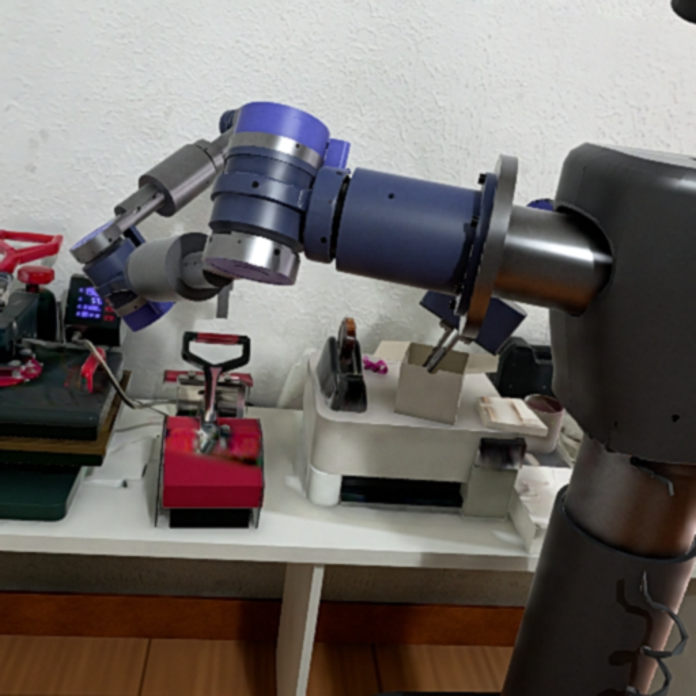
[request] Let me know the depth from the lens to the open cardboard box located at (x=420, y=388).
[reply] Approx. 49.8 in.
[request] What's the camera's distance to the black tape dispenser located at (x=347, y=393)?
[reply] Approx. 49.5 in.
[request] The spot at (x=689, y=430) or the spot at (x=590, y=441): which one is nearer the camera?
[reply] The spot at (x=689, y=430).
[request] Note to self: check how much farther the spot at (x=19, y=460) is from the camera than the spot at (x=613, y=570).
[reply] Approx. 15.5 in.
